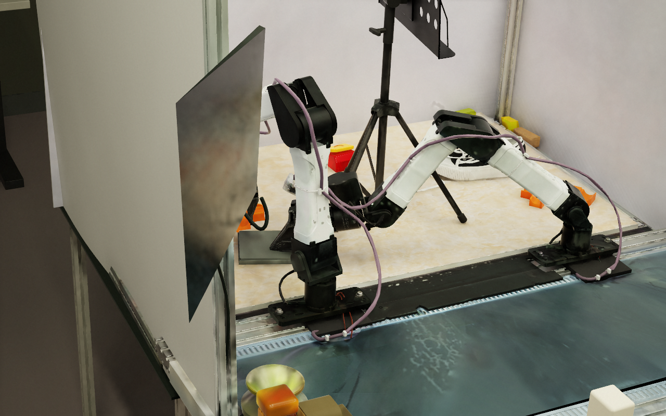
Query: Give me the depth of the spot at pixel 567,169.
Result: about 10 ft
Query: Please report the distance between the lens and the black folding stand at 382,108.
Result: about 9 ft
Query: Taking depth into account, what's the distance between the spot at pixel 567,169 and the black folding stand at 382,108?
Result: about 2 ft
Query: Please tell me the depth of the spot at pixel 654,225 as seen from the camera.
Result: about 10 ft
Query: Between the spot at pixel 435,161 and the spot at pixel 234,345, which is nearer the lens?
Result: the spot at pixel 234,345
